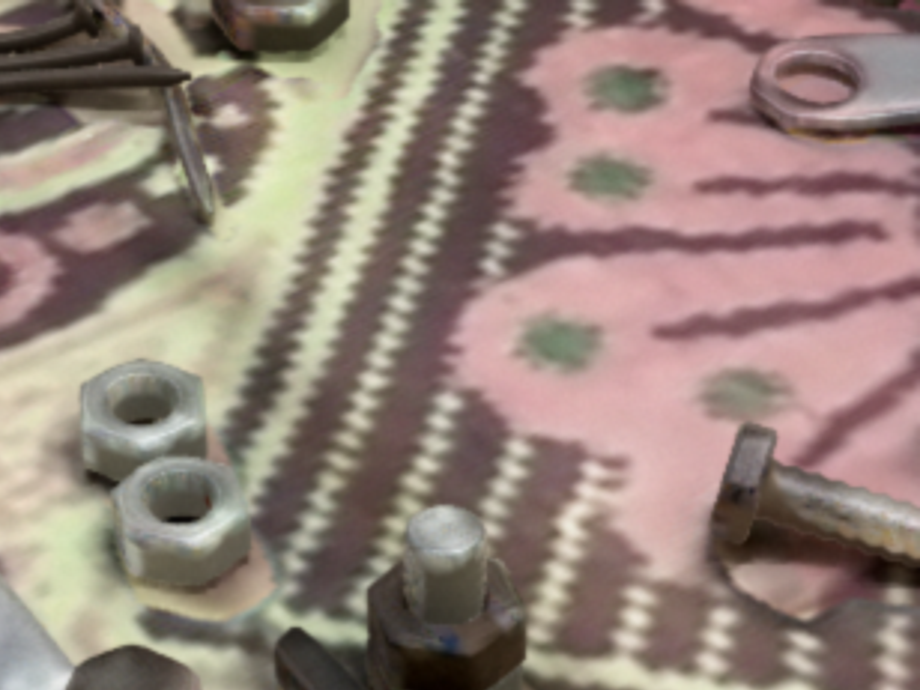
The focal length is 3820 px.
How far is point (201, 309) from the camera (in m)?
0.392
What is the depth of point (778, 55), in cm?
41.7
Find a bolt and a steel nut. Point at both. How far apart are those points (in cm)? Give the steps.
Bolt: at (834, 515), depth ≈ 35.6 cm
Steel nut: at (129, 389), depth ≈ 37.5 cm
Difference across the image ≈ 6.7 cm
Depth difference = 37.5 - 35.6 = 1.9 cm
Distance = sqrt(difference across the image^2 + depth difference^2) = sqrt(6.7^2 + 1.9^2) = 7.0 cm
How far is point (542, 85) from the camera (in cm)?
41.9
